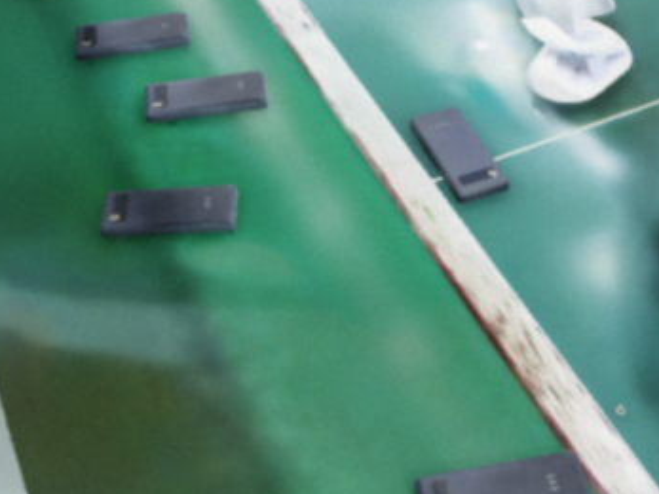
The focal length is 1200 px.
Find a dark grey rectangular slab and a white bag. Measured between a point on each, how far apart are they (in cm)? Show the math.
Dark grey rectangular slab: at (447, 135), depth ≈ 106.4 cm
White bag: at (555, 73), depth ≈ 106.1 cm
Difference in the image plane ≈ 11.0 cm
Depth difference = 106.4 - 106.1 = 0.3 cm
Straight-line distance = √(difference in the image plane² + depth difference²) = √(11.0² + 0.3²) = 11.0 cm
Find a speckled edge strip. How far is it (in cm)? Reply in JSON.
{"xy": [481, 285], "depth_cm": 94.8}
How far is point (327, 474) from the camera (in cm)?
83.4
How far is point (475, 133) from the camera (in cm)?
106.7
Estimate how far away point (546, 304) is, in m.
0.93
